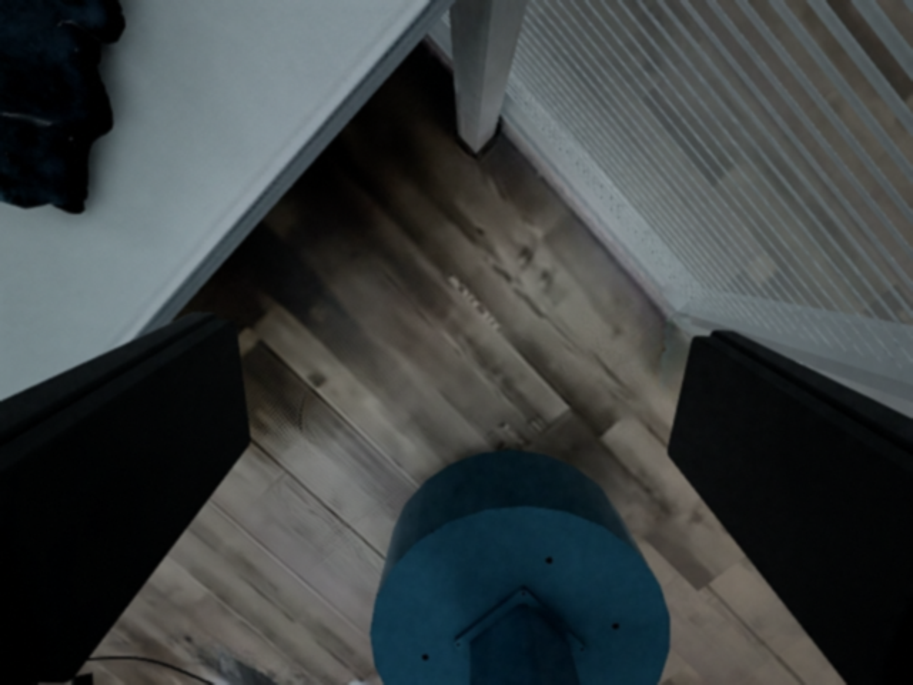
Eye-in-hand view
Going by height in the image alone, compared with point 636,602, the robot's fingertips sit higher.
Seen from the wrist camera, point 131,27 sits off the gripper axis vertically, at 10.5 centimeters up.
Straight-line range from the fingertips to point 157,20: 27.7 centimeters.
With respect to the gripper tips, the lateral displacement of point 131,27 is 16.4 centimeters left.
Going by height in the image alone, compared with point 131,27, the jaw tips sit lower.
